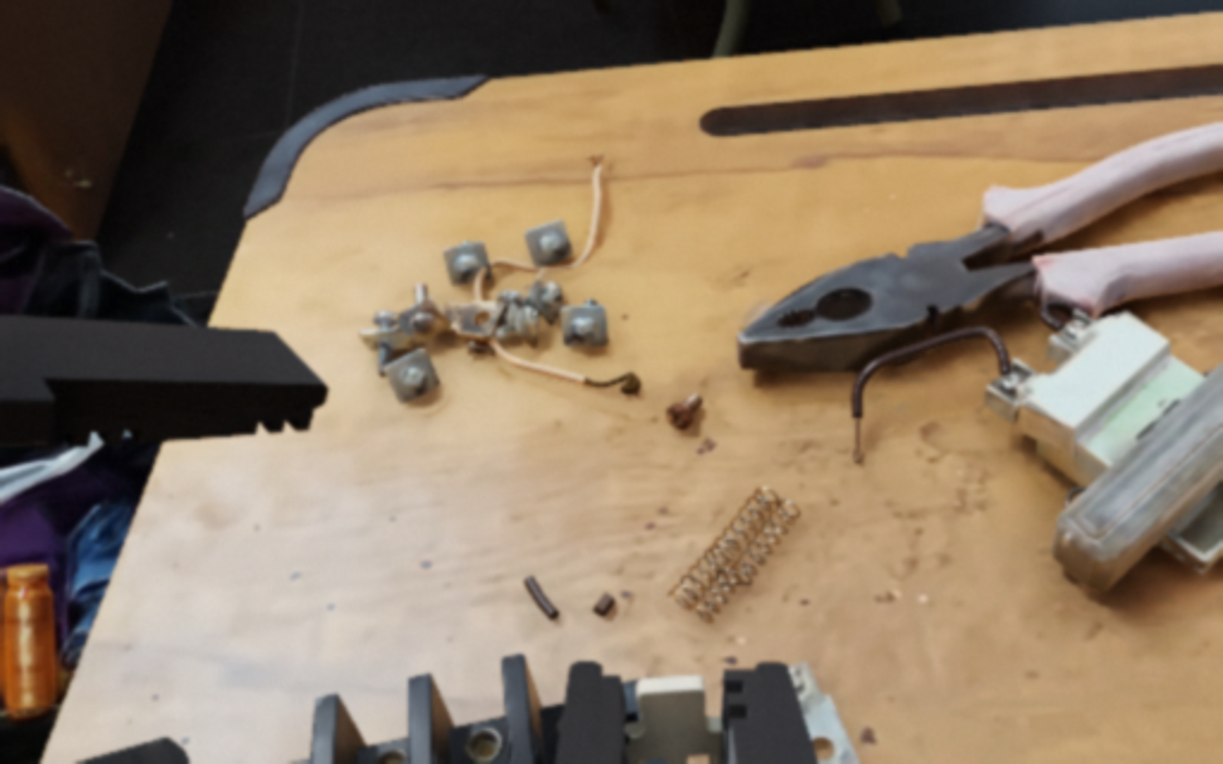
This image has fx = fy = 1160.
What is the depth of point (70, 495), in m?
1.032
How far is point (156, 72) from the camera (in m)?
1.882
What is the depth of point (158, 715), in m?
0.274
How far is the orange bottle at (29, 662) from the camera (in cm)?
92.8
